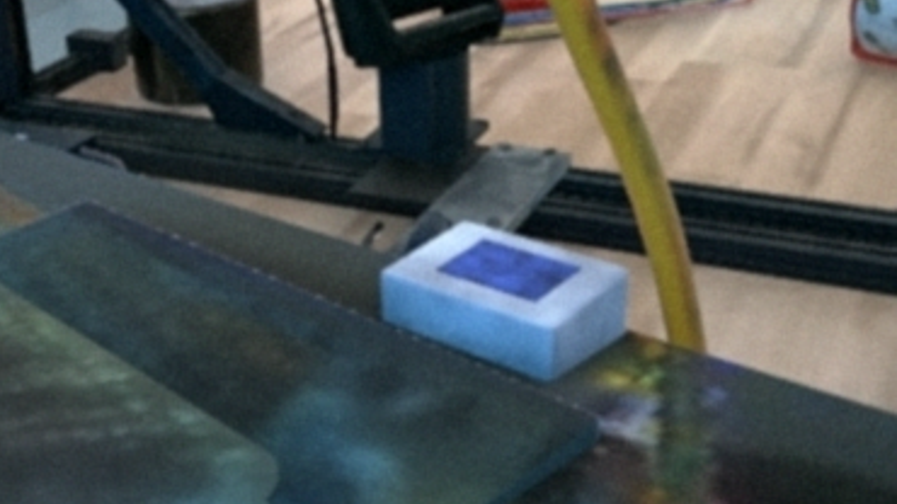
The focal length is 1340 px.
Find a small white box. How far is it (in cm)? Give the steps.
Pixel: (580, 294)
Edges: (387, 266), (621, 334)
Size in the image = sqrt((621 - 387)^2 + (334 - 266)^2) = 244 px
Actual size ≈ 6.0 cm
Distance from the camera = focal length * actual size / size in the image = 1340 * 6.0 / 244 = 33.0 cm
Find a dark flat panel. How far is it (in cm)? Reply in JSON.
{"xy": [340, 413], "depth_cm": 29.6}
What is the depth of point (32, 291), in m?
0.36
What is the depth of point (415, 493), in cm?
26.9
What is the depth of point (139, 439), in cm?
28.9
